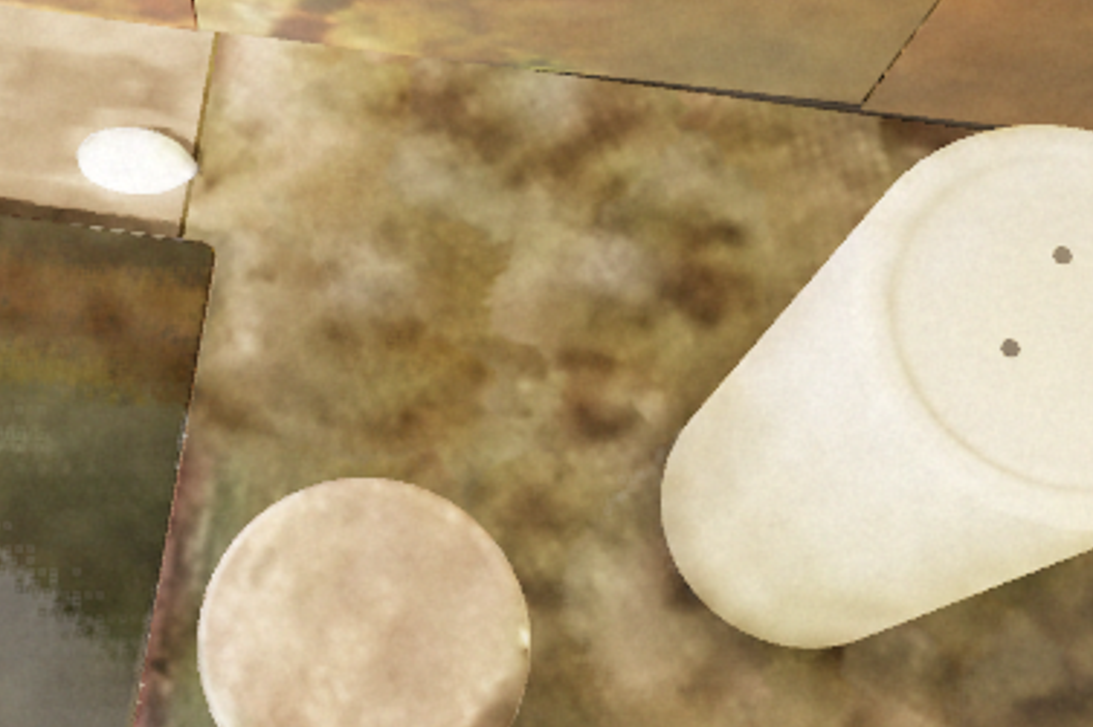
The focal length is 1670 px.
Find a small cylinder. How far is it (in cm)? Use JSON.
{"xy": [352, 693], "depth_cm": 14.7}
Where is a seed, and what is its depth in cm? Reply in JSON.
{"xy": [143, 163], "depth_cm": 24.3}
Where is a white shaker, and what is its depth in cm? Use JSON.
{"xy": [1042, 421], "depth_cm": 14.5}
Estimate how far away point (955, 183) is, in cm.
15.1
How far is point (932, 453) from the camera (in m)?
0.14
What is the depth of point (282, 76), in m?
0.25
